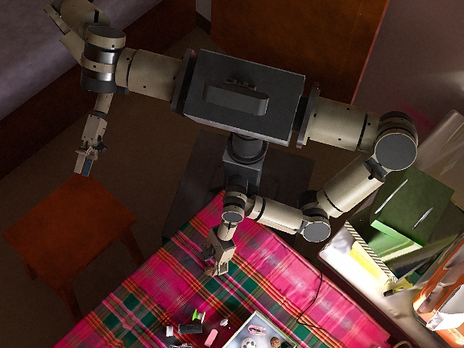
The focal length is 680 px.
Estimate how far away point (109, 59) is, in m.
1.864
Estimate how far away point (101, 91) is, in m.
1.900
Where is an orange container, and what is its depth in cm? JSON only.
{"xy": [422, 309], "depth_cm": 180.2}
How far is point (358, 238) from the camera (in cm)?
202.0
